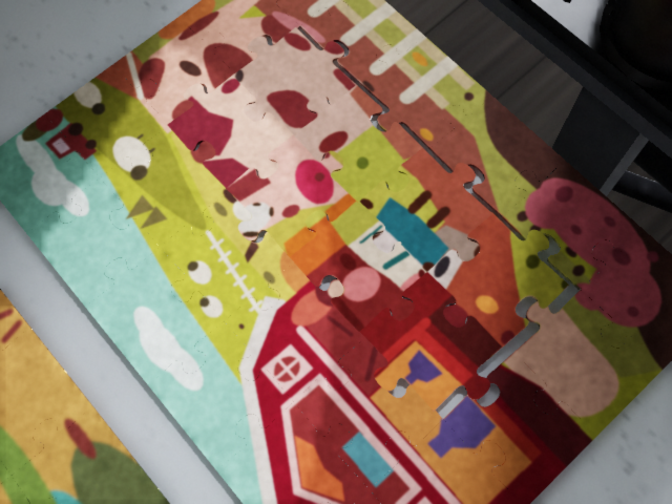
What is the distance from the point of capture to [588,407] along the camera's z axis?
34.2cm

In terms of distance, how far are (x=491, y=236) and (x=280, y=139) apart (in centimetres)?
12.0

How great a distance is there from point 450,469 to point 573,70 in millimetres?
216

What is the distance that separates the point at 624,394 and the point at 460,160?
5.45 inches

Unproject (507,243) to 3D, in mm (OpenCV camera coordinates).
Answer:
(85, -4, 370)

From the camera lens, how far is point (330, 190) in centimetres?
38.3

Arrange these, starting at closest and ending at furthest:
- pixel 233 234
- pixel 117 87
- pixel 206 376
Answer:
pixel 206 376
pixel 233 234
pixel 117 87

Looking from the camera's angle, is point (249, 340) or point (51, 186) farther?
point (51, 186)

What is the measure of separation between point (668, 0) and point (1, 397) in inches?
13.86

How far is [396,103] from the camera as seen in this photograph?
15.71 inches

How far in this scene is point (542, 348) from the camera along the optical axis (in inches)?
13.87

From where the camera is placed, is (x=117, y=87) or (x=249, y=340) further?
(x=117, y=87)

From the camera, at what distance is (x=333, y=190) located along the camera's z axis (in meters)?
0.383

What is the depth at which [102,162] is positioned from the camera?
1.289ft

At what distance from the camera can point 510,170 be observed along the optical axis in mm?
384

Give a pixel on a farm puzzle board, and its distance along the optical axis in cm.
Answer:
[635, 332], 35.3 cm

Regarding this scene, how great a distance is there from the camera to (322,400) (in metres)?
0.347

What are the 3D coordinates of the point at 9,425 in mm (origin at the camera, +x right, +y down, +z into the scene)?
(-151, 81, 348)
